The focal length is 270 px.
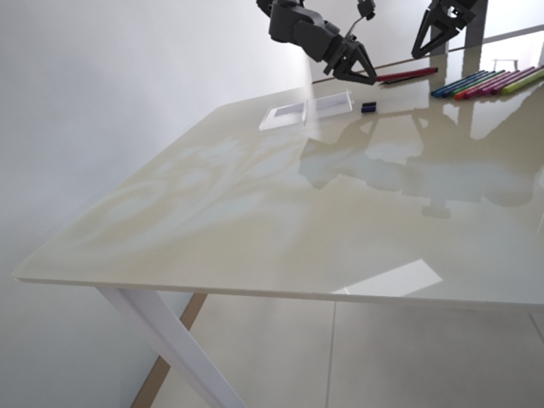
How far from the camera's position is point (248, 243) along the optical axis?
0.31 meters

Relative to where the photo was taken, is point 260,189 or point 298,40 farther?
point 298,40

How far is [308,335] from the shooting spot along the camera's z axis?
98.6 centimetres

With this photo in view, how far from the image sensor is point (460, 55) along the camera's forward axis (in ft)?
2.27

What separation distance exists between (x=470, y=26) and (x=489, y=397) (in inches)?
41.03

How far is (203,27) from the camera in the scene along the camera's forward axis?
1417 mm

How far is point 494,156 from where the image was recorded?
1.044 feet

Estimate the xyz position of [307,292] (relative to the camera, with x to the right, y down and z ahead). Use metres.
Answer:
(0.031, 0.077, 0.234)

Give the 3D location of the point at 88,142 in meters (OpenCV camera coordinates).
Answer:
(-0.542, -0.183, 0.801)

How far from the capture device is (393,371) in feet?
2.70

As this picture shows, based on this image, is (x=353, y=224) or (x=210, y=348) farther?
(x=210, y=348)

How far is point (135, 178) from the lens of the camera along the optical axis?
596 mm

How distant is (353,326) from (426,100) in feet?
2.56

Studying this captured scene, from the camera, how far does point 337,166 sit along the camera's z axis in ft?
1.31

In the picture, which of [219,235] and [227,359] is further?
[227,359]

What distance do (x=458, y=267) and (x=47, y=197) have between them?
865 millimetres

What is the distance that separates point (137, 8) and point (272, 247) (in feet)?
3.82
